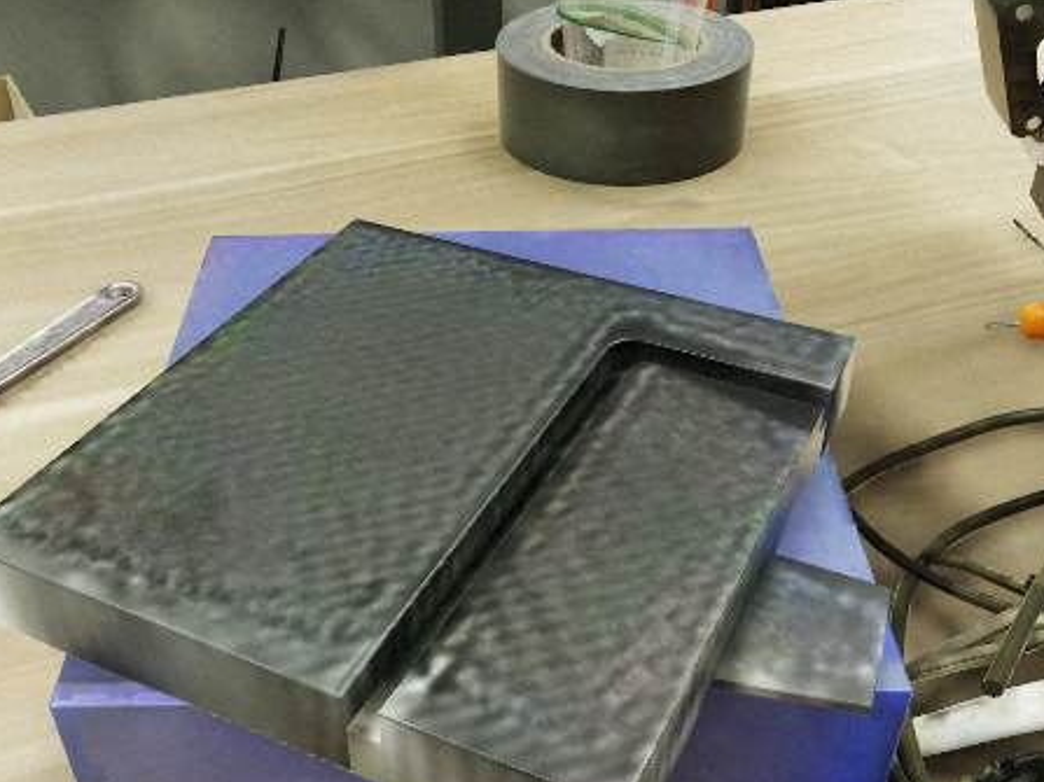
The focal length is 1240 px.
- How wide is the black rectangular slab?
(A) 61 millimeters (B) 103 millimeters (C) 173 millimeters
- (C)
- Between the black tape roll and the black rectangular slab, which is further from where the shot was taken?
(A) the black rectangular slab (B) the black tape roll
- (B)
- How much distance separates the camera from the adjustable wrench?
(A) 233 millimeters (B) 501 millimeters (C) 109 millimeters
- (B)
